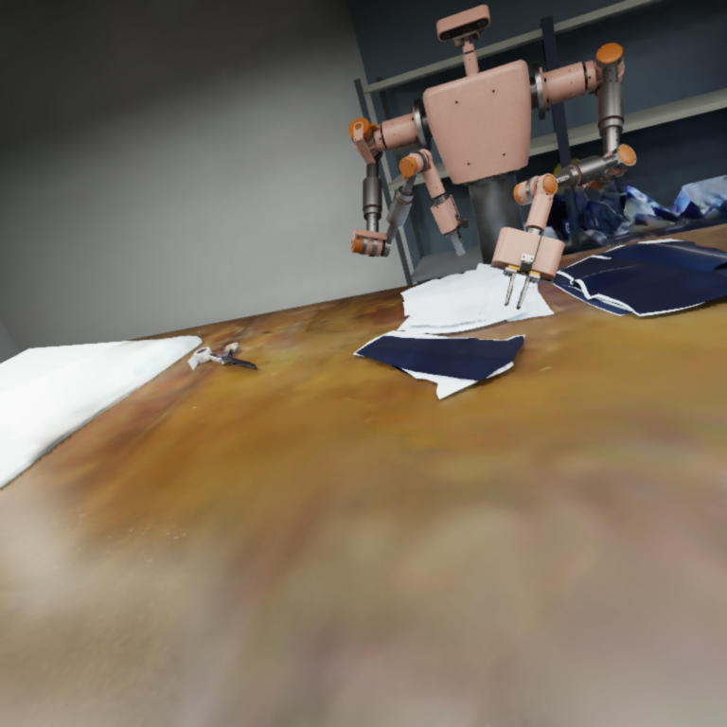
- camera-to-surface at (559, 499) distance: 79.5 cm
- the surface at (137, 704) distance from lens: 68.0 cm
- distance camera to the surface at (577, 612): 62.7 cm
- closest between the surface at (373, 487) and the surface at (521, 353): the surface at (373, 487)
- the surface at (337, 684) depth value: 62.9 cm
- the surface at (180, 468) distance from viewpoint: 119.3 cm
- the surface at (521, 353) to the surface at (180, 468) dist: 79.7 cm
